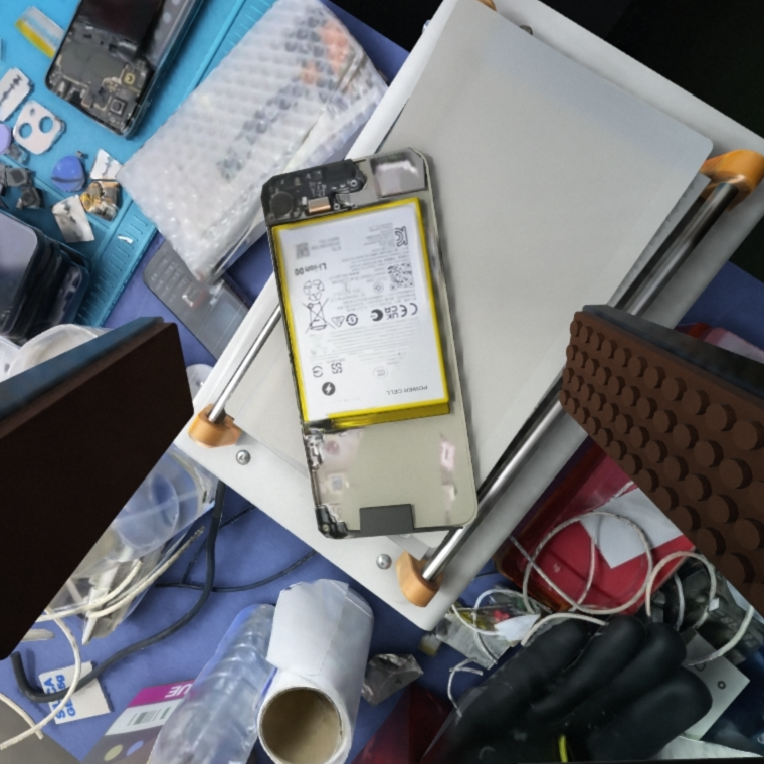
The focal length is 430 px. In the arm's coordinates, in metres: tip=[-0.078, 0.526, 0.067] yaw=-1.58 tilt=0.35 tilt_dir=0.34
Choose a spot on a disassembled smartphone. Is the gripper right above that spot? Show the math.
Disassembled smartphone: at (411, 432)
Going straight down, the gripper lands at: (395, 344)
Error right in the image ≈ 0.006 m
Error up in the image ≈ -0.040 m
Image right, in the arm's axes = (cos(yaw), sin(yaw)) = (cos(-1.58), sin(-1.58)) = (-0.009, -1.000)
Image up, in the arm's axes = (-sin(yaw), cos(yaw)) = (1.000, -0.009)
Move = error right · image right + error up · image up = 0.006 · (-0.009, -1.000) + (-0.040) · (1.000, -0.009) = (-0.040, -0.006) m
Goal = tip + move = (-0.078, 0.526) + (-0.040, -0.006) = (-0.118, 0.520) m
Length of the move = √((-0.040)² + (-0.006)²) = 0.040 m
Lined up (within 0.02 m)? 0.040 ≥ 0.02, so no
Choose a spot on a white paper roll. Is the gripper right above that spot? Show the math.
White paper roll: at (326, 621)
Going straight down, the gripper lands at: (395, 344)
Error right in the image ≈ -0.051 m
Error up in the image ≈ -0.173 m
Image right, in the arm's axes = (cos(yaw), sin(yaw)) = (cos(-1.58), sin(-1.58)) = (-0.009, -1.000)
Image up, in the arm's axes = (-sin(yaw), cos(yaw)) = (1.000, -0.009)
Move = error right · image right + error up · image up = -0.051 · (-0.009, -1.000) + (-0.173) · (1.000, -0.009) = (-0.173, 0.053) m
Goal = tip + move = (-0.078, 0.526) + (-0.173, 0.053) = (-0.251, 0.579) m
Length of the move = √((-0.173)² + 0.053²) = 0.181 m
Lined up (within 0.02 m)? 0.181 ≥ 0.02, so no
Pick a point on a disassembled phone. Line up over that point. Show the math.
Disassembled phone: at (124, 49)
Going straight down, the gripper lands at: (395, 344)
Error right in the image ≈ -0.194 m
Error up in the image ≈ 0.216 m
Image right, in the arm's axes = (cos(yaw), sin(yaw)) = (cos(-1.58), sin(-1.58)) = (-0.009, -1.000)
Image up, in the arm's axes = (-sin(yaw), cos(yaw)) = (1.000, -0.009)
Move = error right · image right + error up · image up = -0.194 · (-0.009, -1.000) + 0.216 · (1.000, -0.009) = (0.218, 0.192) m
Goal = tip + move = (-0.078, 0.526) + (0.218, 0.192) = (0.140, 0.718) m
Length of the move = √(0.218² + 0.192²) = 0.290 m
Lined up before the move (within 0.02 m)? 0.290 ≥ 0.02, so no
